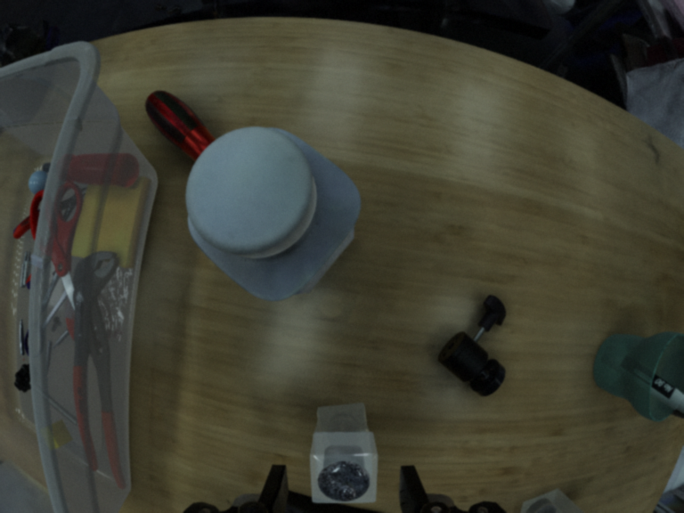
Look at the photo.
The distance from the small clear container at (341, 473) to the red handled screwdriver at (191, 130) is 0.251 metres.
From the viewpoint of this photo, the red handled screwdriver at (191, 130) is 0.211 metres away.
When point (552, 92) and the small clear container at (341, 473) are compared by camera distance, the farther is point (552, 92).
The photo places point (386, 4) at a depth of 0.289 metres.
